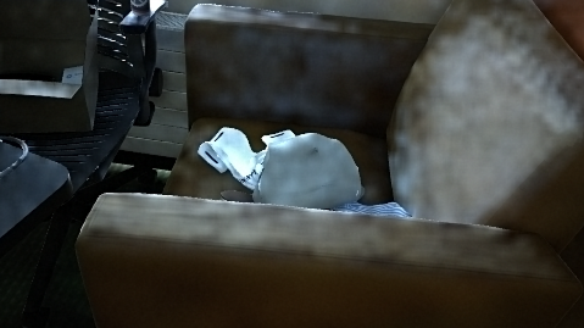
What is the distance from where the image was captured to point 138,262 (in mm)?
597

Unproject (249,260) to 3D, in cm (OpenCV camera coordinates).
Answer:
(-5.4, 12.1, 59.4)

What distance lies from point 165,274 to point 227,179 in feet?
1.416

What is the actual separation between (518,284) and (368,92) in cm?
66.9

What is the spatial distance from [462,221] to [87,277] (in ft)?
1.806

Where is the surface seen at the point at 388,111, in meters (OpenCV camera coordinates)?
(0.249, -0.136, 1.213)

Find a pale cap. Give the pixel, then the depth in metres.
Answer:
(289, 173), 0.897 metres

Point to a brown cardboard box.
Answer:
[72, 39]

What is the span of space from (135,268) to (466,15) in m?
0.792

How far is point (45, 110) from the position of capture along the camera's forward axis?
1044 mm

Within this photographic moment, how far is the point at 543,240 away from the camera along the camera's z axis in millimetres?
669

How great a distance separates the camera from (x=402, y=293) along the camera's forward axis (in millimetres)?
619

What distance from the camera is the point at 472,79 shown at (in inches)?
32.69

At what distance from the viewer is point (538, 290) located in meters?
0.613

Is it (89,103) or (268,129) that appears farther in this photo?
(268,129)

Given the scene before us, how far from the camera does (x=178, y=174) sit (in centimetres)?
106.7

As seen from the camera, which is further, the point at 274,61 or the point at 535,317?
the point at 274,61

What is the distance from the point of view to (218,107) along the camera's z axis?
4.016ft

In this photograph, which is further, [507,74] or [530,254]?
[507,74]
